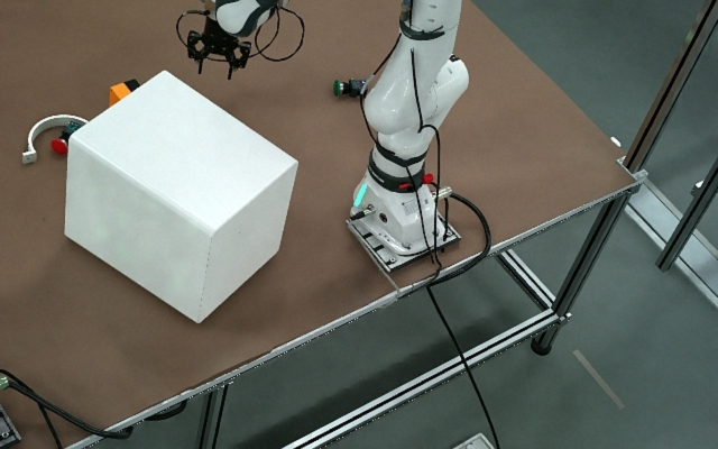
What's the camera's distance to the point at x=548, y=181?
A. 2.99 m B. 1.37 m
A
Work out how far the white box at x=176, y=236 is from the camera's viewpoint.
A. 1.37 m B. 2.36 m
B
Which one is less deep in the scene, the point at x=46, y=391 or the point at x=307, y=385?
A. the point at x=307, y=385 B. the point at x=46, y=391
B
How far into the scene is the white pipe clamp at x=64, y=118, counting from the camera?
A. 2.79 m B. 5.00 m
A
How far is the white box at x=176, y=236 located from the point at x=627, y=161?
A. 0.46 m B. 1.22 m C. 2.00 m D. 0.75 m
B
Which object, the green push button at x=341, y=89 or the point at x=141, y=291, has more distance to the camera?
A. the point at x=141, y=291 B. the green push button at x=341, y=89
B
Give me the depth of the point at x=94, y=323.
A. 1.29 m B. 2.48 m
B
